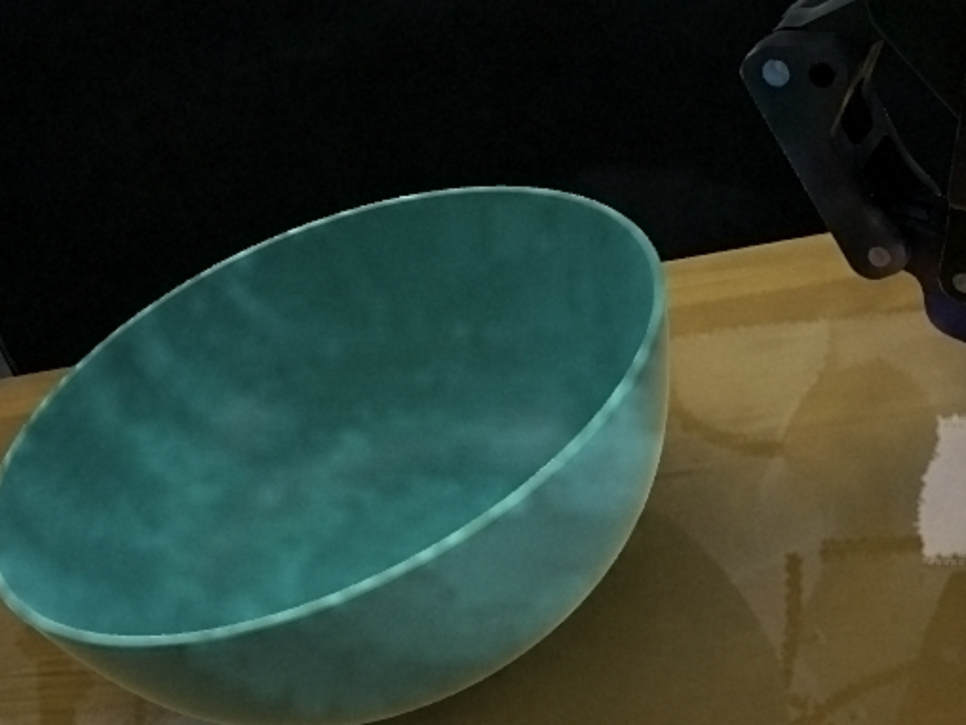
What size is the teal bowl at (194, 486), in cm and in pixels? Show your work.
Real span: about 16.6 cm
Edges: (36, 628), (667, 313)
Span in pixels = sqrt((667 - 36)^2 + (628 - 313)^2) = 705 px
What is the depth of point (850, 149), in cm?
27.7
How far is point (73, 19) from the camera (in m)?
0.52
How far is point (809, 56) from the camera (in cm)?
26.1
